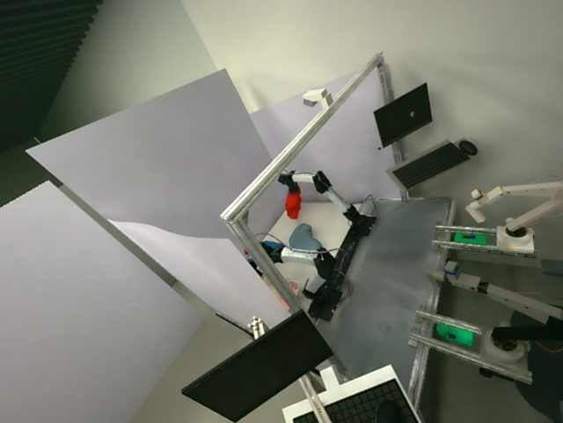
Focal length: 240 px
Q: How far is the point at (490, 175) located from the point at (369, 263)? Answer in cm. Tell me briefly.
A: It comes to 90 centimeters.
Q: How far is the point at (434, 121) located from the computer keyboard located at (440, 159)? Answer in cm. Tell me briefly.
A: It comes to 25 centimeters.
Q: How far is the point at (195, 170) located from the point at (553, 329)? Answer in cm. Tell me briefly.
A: It comes to 170 centimeters.
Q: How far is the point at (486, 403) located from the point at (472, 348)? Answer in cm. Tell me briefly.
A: It comes to 28 centimeters.
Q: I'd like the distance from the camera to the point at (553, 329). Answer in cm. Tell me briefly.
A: Around 63 centimeters.
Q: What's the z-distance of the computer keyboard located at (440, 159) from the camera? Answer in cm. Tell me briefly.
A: It's about 130 centimeters away.
